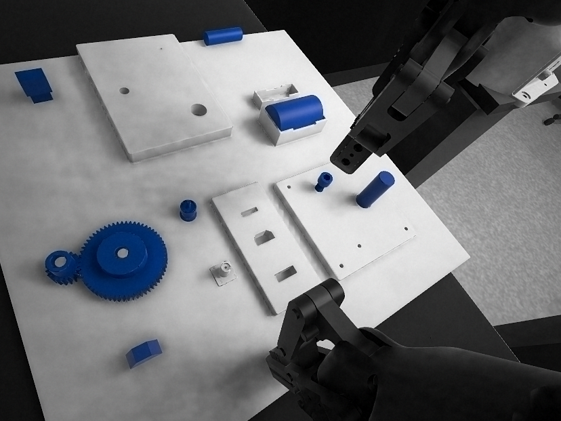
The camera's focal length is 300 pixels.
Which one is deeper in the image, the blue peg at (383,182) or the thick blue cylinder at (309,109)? The thick blue cylinder
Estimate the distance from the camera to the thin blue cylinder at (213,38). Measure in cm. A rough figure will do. ~37 cm
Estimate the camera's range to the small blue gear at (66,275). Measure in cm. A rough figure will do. ~20 cm
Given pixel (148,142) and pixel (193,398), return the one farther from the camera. Pixel (148,142)
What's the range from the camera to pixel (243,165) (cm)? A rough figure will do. ~30 cm
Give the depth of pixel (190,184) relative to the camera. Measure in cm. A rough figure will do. ~28 cm
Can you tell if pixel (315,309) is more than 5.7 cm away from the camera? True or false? True
